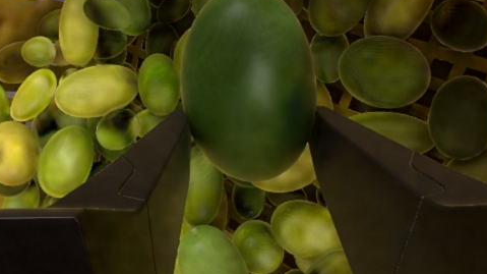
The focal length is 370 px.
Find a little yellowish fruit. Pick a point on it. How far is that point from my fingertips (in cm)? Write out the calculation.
Where the fingertips would meet: pixel (246, 123), depth ≈ 11.2 cm
Little yellowish fruit: pixel (9, 167), depth ≈ 26.4 cm
Ahead = object depth - fingertip depth = 26.4 - 11.2 = 15.2 cm
Right of the fingertips ≈ -15.2 cm
Down from the fingertips ≈ 3.4 cm
Straight-line distance = √(ahead² + right² + down²) = √(15.2² + (-15.2)² + 3.4²) = 21.8 cm
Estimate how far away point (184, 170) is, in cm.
9.4
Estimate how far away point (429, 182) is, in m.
0.064
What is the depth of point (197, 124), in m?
0.096
